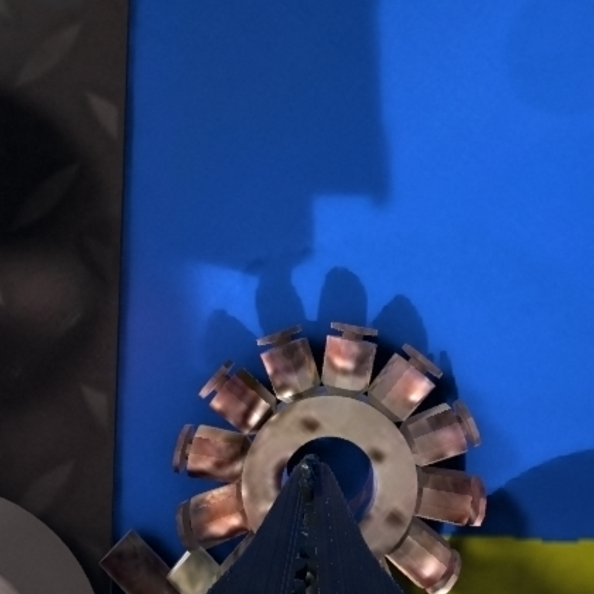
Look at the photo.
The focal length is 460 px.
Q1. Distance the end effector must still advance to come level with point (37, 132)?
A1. around 7.9 cm

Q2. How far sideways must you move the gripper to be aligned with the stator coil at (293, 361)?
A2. left by 0.6 cm

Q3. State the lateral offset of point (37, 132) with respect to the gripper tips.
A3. left by 9.0 cm

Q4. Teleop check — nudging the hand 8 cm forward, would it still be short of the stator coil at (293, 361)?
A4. no

